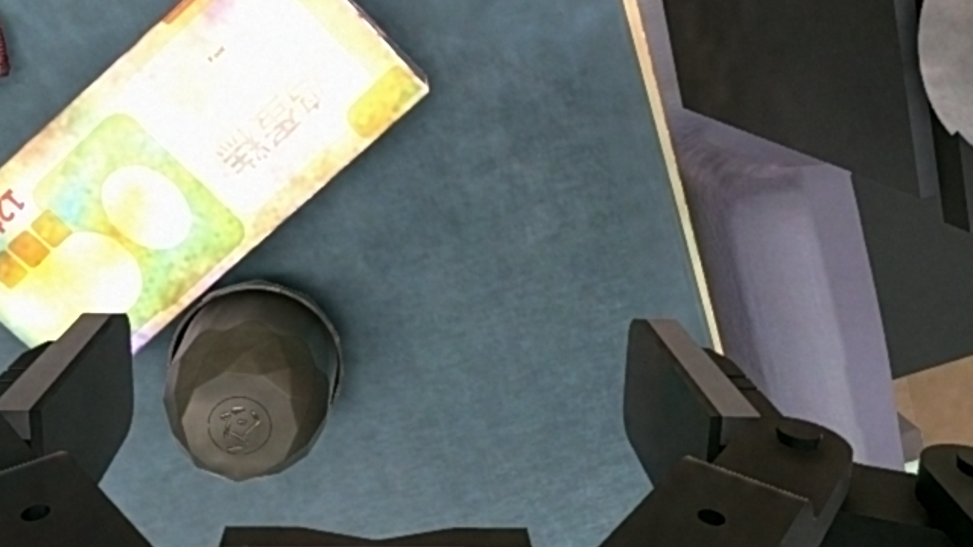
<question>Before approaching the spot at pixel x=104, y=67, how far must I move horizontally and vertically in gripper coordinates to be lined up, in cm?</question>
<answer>It's 13.0 cm to the left and 2.9 cm up in the gripper's frame.</answer>
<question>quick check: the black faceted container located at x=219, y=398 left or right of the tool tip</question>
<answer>That's left.</answer>
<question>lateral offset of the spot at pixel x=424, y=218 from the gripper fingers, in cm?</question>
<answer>Best guess: 1.9 cm to the right.</answer>
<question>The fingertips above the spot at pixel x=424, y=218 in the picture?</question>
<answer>No.</answer>
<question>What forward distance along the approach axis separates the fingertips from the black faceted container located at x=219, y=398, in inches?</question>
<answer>About 7.1 in.</answer>
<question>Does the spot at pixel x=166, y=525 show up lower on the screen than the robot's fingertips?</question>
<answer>Yes.</answer>
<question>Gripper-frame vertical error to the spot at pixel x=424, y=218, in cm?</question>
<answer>The TCP, moving up or down in the gripper's own frame to center on the spot at pixel x=424, y=218, needs to go 4.4 cm down.</answer>
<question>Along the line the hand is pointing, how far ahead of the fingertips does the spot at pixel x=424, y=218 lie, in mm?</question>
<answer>Still 255 mm.</answer>
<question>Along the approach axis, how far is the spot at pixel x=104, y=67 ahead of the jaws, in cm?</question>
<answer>25.2 cm or so.</answer>
